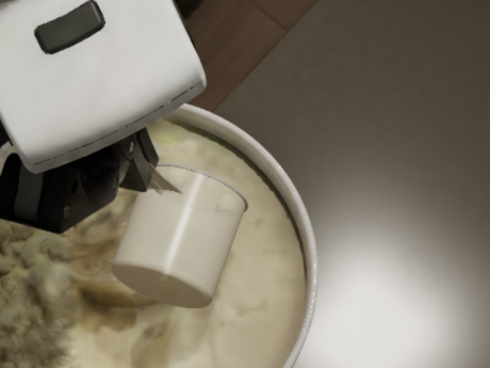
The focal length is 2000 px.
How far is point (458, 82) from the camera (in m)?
0.97
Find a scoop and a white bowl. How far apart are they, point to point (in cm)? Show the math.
Scoop: pixel (157, 257), depth ≈ 82.2 cm
White bowl: pixel (312, 286), depth ≈ 86.7 cm
Offset across the image ≈ 6.9 cm
Depth offset = 86.7 - 82.2 = 4.5 cm
Straight-line distance = sqrt(offset across the image^2 + depth offset^2) = sqrt(6.9^2 + 4.5^2) = 8.2 cm
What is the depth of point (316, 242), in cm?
94.7
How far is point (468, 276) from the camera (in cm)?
94.1
